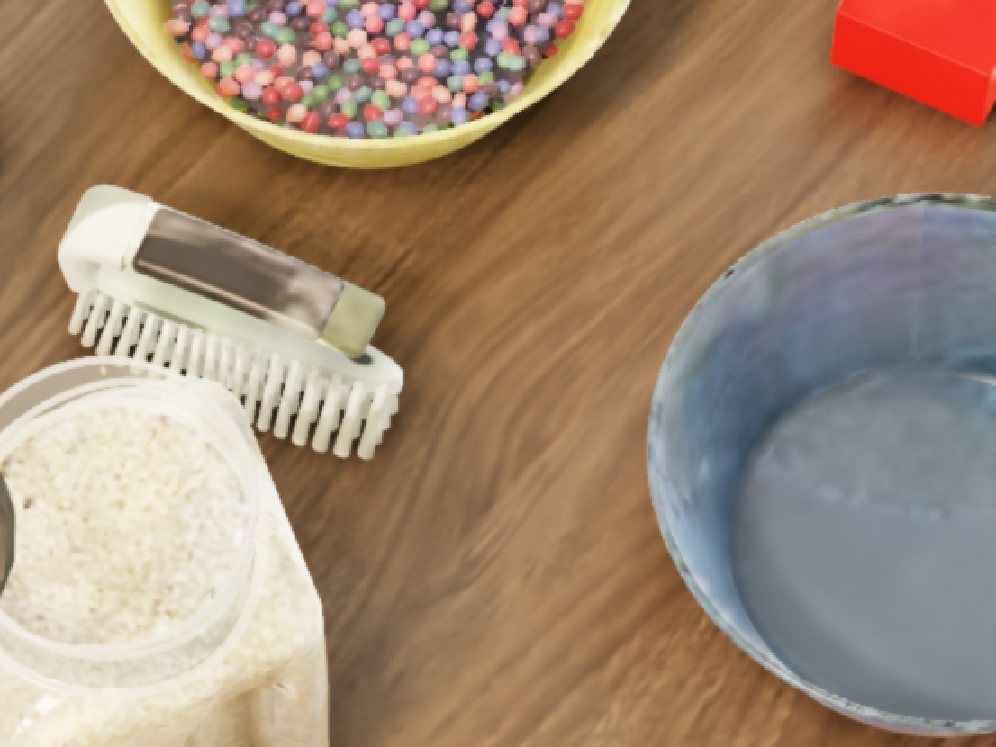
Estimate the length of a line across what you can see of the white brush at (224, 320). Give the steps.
True span ≈ 11.0 cm
Edge pixels: (59, 247), (396, 396)
Apparent span = √((396 − 59)² + (396 − 247)²) = 368 px
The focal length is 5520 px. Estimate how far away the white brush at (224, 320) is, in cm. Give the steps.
Depth = focal length × true span / apparent span = 5520 × 11.0 / 368 = 165.0 cm
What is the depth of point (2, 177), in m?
1.719
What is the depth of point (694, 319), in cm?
161.5
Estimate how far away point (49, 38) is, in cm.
174.4
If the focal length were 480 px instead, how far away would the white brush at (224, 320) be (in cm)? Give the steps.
Depth = focal length × true span / apparent span = 480 × 11.0 / 368 = 14.3 cm
